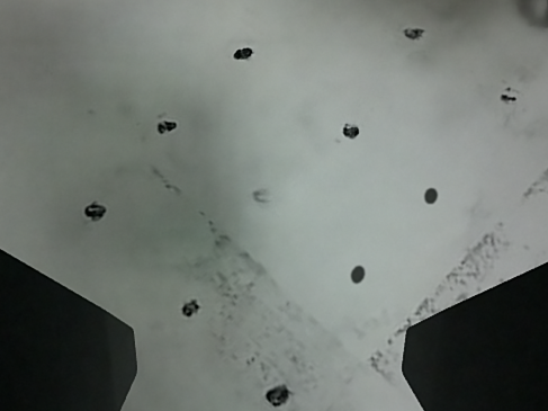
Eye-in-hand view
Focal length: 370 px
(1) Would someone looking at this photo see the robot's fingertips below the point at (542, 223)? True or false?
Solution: True.
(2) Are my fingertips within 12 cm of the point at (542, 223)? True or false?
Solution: False.
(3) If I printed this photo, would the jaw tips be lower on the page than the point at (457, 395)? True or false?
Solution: False.
